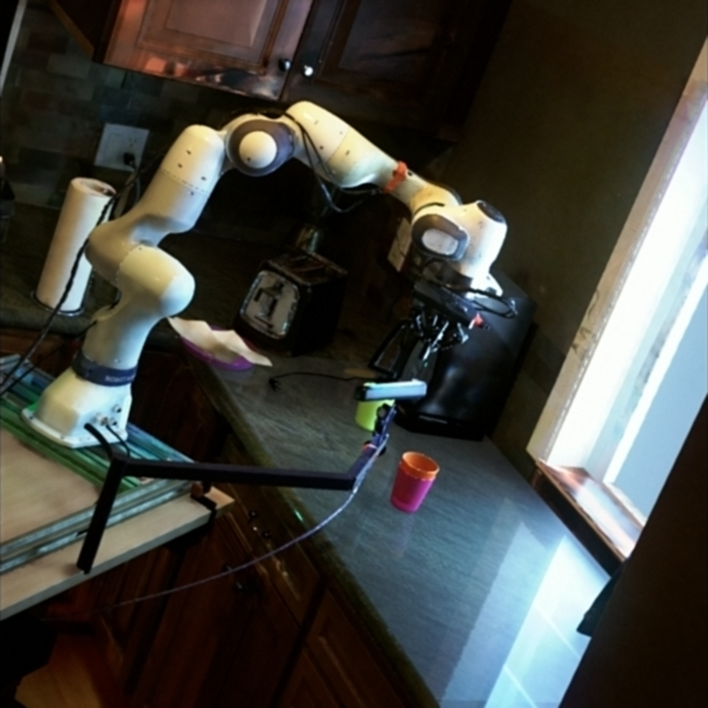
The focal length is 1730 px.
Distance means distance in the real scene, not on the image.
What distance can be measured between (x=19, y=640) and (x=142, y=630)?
615 mm

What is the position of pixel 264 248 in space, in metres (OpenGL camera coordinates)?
(-0.238, 0.279, -4.573)

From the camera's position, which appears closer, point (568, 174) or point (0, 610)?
point (0, 610)

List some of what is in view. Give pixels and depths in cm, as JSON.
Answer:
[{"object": "creased white sheet", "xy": [205, 340], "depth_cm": 383.8}]

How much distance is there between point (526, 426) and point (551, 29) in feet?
2.99

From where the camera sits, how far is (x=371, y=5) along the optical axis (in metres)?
3.92

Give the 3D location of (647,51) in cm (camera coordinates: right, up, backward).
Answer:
(61.7, 63.6, -362.9)

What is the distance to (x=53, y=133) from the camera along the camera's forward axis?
420.6cm

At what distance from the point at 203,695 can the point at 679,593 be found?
1599 millimetres

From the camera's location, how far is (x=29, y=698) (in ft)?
13.21

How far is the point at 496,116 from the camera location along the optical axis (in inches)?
161.00

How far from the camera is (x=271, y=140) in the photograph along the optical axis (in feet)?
10.52

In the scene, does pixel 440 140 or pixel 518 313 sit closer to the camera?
pixel 518 313

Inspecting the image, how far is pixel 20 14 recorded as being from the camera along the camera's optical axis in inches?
158.07

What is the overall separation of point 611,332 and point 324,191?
2.428 ft

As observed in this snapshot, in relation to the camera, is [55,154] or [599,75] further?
[55,154]

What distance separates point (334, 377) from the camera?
12.947 feet

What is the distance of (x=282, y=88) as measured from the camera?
12.940ft
